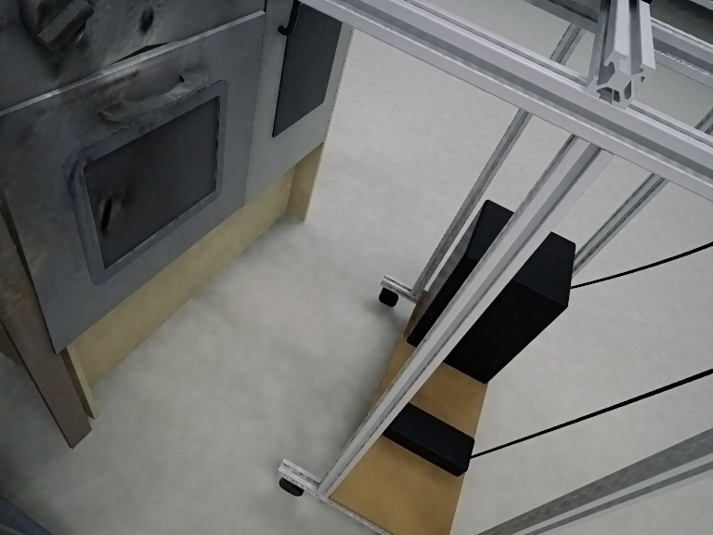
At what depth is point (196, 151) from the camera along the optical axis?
0.578 m

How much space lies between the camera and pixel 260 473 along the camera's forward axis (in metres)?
0.760

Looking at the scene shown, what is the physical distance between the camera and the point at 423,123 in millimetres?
1583

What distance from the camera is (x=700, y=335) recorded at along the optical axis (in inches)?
49.64

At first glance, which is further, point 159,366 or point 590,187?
point 590,187

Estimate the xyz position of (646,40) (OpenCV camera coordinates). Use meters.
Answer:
(0.138, -0.108, 0.225)

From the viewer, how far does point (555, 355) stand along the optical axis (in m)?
1.083

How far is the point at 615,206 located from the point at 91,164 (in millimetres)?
1584

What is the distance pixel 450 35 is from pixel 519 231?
0.380 feet

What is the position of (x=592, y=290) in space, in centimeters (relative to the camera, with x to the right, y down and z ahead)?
(63.3, 6.1, 126.4)

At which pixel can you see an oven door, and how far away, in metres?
(123, 184), 0.492 metres

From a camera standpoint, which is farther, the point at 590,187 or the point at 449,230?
the point at 590,187

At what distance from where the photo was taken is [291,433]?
0.813m

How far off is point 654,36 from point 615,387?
934 mm

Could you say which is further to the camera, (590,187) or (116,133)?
(590,187)

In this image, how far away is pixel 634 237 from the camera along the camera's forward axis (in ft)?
4.851

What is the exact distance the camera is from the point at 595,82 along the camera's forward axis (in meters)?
0.212

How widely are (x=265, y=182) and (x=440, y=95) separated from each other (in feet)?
3.752
